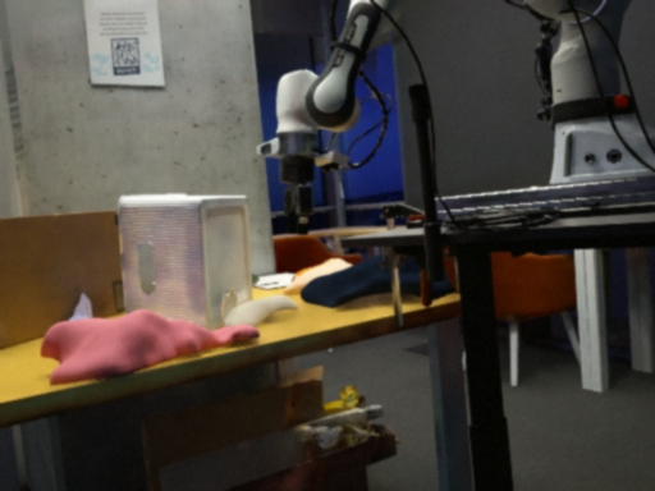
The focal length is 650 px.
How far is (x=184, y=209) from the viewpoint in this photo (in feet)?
4.087

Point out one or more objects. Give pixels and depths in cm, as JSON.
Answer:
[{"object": "pink cloth", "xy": [124, 353], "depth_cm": 102.3}, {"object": "dark blue cloth", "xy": [361, 280], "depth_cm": 145.5}, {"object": "white cloth", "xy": [257, 311], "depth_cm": 133.8}]

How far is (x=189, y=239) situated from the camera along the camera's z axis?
4.100 feet

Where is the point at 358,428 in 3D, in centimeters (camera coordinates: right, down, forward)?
(9.6, 56.3, 198.7)

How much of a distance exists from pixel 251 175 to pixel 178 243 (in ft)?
3.004

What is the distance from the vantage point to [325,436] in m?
1.950

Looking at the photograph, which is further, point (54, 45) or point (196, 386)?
point (196, 386)

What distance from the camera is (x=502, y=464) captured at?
52.22 inches

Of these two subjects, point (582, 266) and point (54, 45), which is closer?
point (54, 45)

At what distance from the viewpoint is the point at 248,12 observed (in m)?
2.137

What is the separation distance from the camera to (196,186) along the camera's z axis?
2.037 m

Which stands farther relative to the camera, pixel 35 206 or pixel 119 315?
pixel 35 206

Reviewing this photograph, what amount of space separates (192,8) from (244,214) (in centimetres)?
83.1

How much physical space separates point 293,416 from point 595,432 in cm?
121.4

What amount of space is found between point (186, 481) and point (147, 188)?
848mm

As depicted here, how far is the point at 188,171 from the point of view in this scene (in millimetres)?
2023

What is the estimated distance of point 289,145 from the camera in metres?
1.360

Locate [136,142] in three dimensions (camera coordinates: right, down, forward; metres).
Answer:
(-0.571, -0.307, 1.934)
